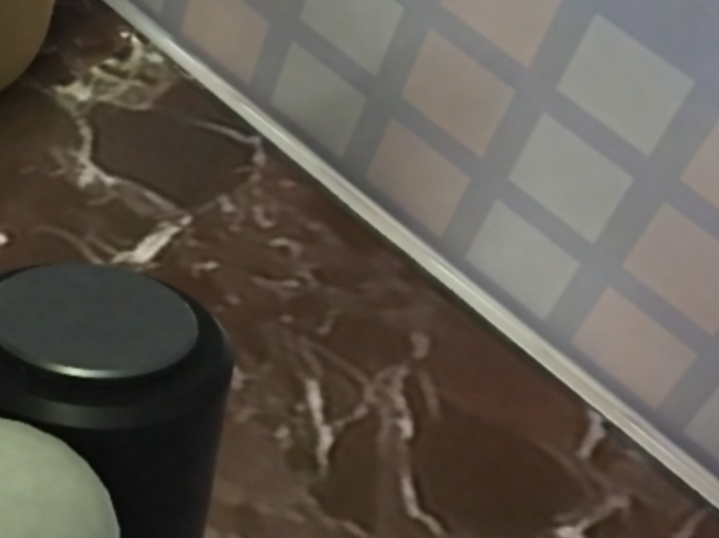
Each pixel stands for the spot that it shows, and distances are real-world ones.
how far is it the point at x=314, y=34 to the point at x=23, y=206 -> Approx. 19.7 cm
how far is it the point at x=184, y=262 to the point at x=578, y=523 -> Approx. 24.2 cm
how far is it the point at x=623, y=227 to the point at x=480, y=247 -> Approx. 9.8 cm
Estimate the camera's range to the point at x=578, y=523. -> Approx. 72.6 cm
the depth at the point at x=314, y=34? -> Approx. 82.0 cm
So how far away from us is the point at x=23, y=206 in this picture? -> Approx. 75.2 cm
